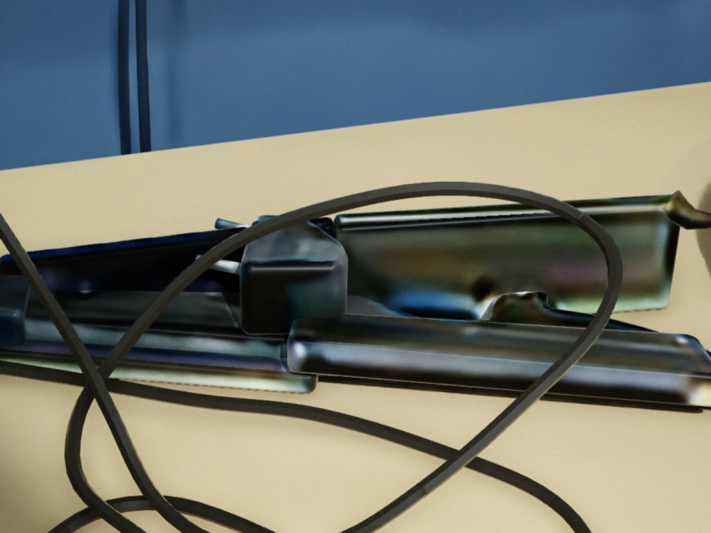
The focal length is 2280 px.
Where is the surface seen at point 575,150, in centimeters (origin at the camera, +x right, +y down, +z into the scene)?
(8.4, -4.4, 87.0)

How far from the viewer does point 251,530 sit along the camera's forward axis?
708mm

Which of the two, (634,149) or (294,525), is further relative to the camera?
(634,149)

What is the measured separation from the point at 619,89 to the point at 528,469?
290 millimetres

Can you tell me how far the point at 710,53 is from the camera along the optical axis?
38.68 inches

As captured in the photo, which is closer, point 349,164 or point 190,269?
point 190,269

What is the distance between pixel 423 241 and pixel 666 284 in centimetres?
9.0

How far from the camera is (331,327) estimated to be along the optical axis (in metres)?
0.750

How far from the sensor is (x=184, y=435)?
746 millimetres

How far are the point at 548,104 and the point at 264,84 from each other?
123 millimetres

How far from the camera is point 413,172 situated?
0.857m

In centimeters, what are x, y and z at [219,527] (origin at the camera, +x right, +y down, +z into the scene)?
(-4.3, 8.2, 71.5)

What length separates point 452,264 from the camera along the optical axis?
2.536 ft

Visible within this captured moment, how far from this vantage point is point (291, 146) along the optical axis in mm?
868

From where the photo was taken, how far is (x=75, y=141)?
93.7 cm

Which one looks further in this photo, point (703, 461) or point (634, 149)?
point (634, 149)

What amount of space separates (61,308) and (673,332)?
212 millimetres
